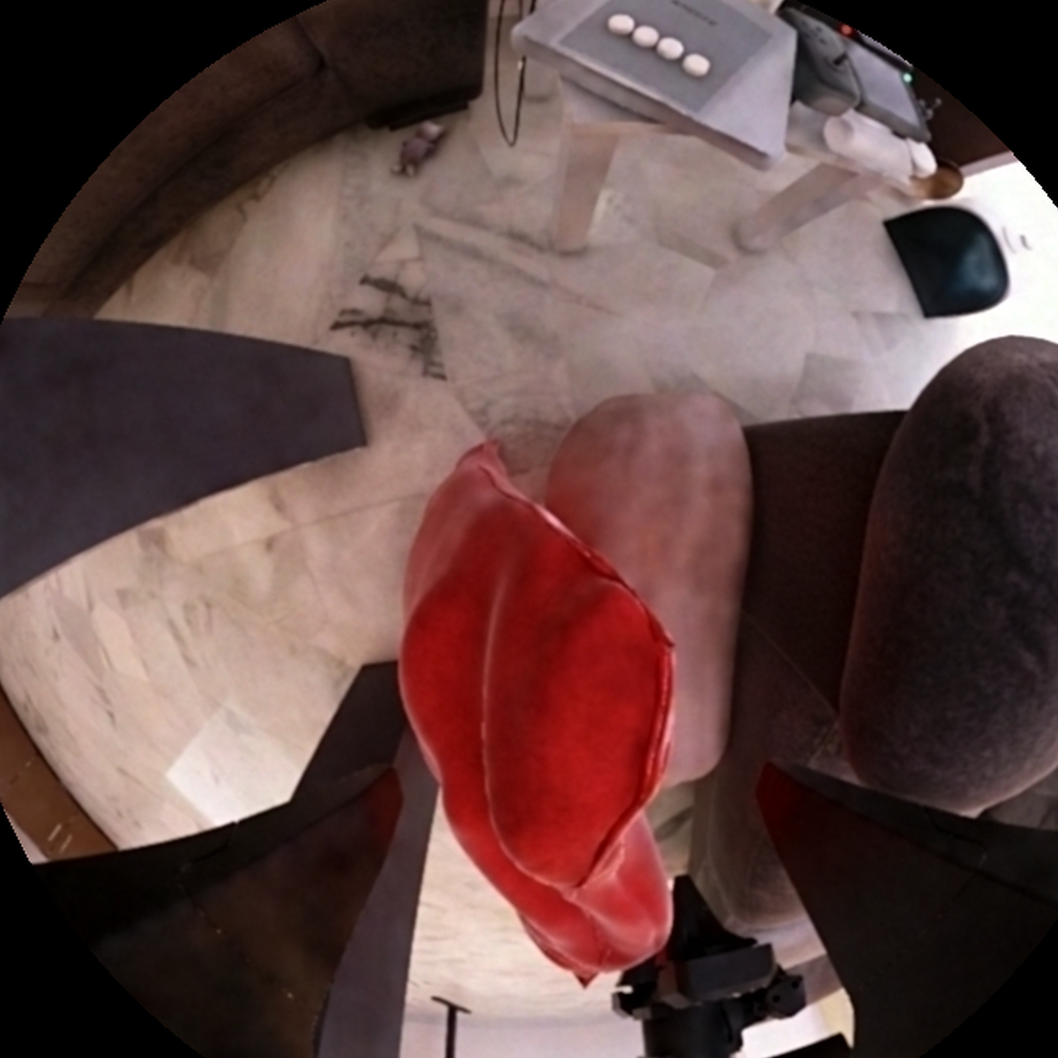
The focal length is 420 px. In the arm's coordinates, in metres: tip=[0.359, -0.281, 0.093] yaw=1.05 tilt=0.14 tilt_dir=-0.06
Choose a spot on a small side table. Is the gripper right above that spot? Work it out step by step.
Small side table: pixel (576, 162)
Going straight down, the gripper lands at: (550, 539)
Gap right in the image ≈ 0.028 m
Gap up in the image ≈ 0.305 m
Image right, in the arm's axes = (cos(yaw), sin(yaw)) = (cos(1.05), sin(1.05)) = (0.498, 0.867)
Image up, in the arm's axes = (-sin(yaw), cos(yaw)) = (-0.867, 0.498)
Move = gap right * image right + gap up * image up = 0.028 * (0.498, 0.867) + 0.305 * (-0.867, 0.498) = (-0.250, 0.176) m
Goal = tip + move = (0.359, -0.281) + (-0.250, 0.176) = (0.109, -0.105) m
Distance to move = sqrt((-0.250)^2 + 0.176^2) = 0.306 m
Lined up (within 0.02 m)? 0.306 >= 0.02, so no
